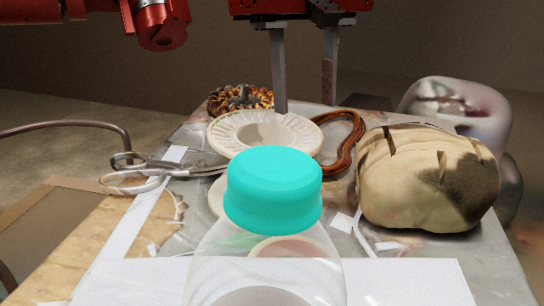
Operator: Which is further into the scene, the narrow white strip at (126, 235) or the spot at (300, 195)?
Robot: the narrow white strip at (126, 235)
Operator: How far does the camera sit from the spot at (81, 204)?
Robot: 1027 mm
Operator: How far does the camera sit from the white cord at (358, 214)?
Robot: 473 mm
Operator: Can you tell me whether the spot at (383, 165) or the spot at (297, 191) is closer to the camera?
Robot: the spot at (297, 191)
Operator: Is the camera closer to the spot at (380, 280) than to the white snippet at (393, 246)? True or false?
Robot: true
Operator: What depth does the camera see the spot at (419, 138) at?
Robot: 441 mm
